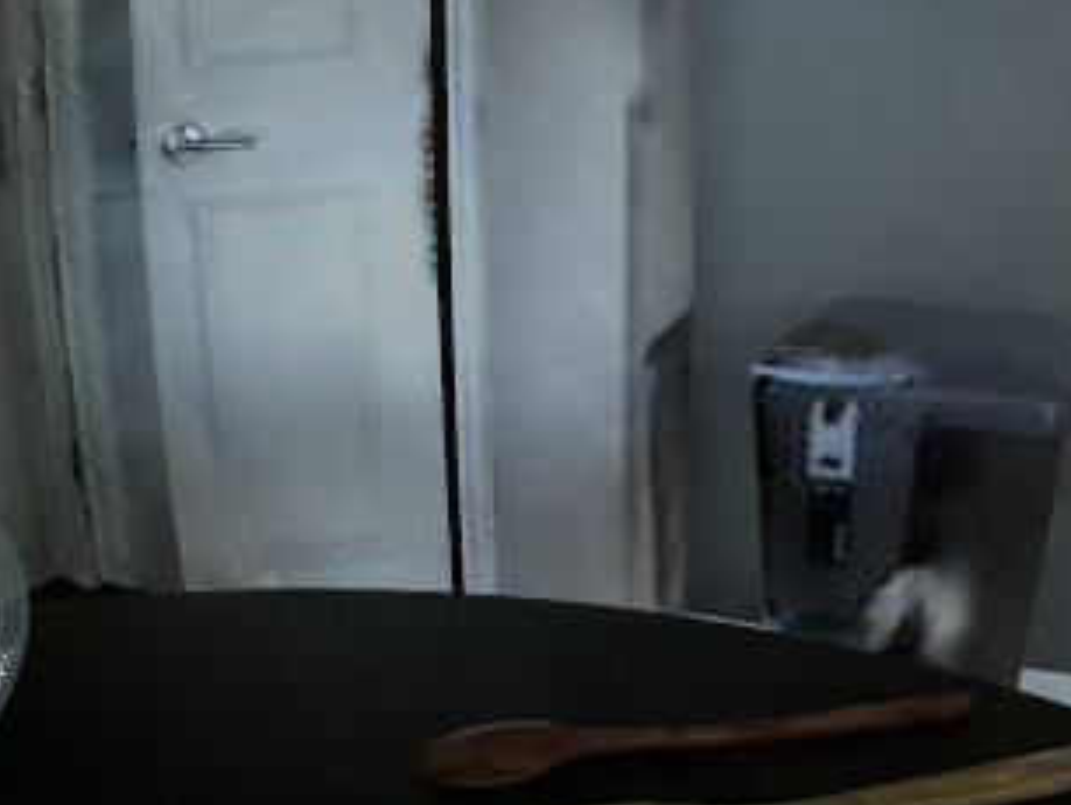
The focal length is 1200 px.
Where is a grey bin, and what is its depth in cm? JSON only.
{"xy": [894, 533], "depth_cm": 141.7}
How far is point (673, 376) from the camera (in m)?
1.887
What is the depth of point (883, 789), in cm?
43.0
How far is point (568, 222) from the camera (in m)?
1.715
